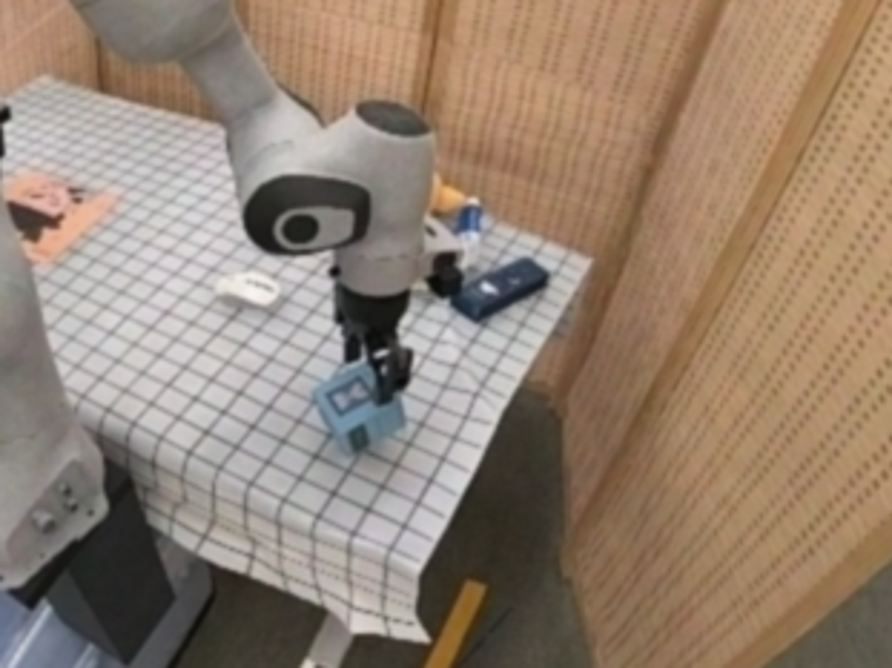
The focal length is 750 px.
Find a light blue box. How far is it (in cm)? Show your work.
Pixel: (354, 431)
Edges: (341, 373), (380, 441)
Apparent size = sqrt((380 - 341)**2 + (441 - 373)**2) = 78 px
Physical size ~ 9.4 cm
Depth = focal length * physical size / apparent size = 750 * 9.4 / 78 = 90.4 cm
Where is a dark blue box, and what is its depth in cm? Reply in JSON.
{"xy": [526, 276], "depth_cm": 117.0}
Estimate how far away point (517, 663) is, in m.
1.570
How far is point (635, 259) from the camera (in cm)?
156.3
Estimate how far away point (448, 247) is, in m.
0.731
